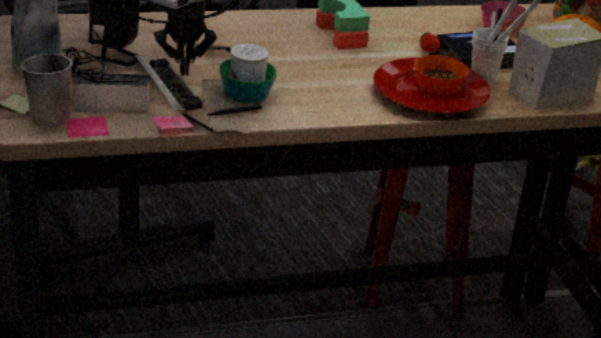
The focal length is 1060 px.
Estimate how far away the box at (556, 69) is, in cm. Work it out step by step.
Physical span: about 20.2 cm
Opposite edges: (550, 107), (565, 19)
Apparent span = sqrt((565 - 550)^2 + (107 - 19)^2) = 89 px
Depth = focal length * physical span / apparent span = 1060 * 20.2 / 89 = 240.6 cm
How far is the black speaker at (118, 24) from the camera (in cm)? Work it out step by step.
Physical span: about 7.2 cm
Opposite edges: (104, 24), (138, 24)
Apparent span = 138 - 104 = 34 px
Depth = focal length * physical span / apparent span = 1060 * 7.2 / 34 = 224.5 cm
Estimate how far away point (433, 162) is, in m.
2.307
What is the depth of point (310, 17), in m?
2.639
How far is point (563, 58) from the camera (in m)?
2.269
